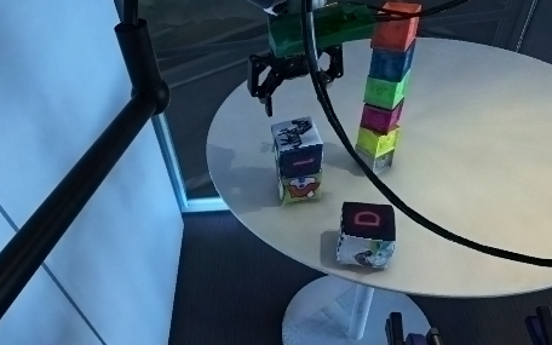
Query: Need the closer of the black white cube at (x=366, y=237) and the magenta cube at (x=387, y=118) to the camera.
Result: black white cube
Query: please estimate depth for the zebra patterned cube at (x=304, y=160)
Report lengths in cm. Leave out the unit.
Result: 74.6
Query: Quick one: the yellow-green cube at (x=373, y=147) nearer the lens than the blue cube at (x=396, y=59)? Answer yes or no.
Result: no
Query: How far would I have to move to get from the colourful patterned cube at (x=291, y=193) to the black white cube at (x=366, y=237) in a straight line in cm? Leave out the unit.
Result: 19.4
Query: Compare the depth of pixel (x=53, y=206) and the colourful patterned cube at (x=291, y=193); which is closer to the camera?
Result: pixel (x=53, y=206)
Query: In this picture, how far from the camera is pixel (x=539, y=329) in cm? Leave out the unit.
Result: 74.8
